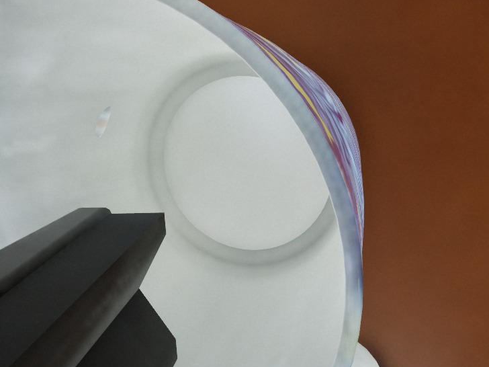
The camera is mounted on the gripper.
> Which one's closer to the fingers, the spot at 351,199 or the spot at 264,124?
the spot at 351,199
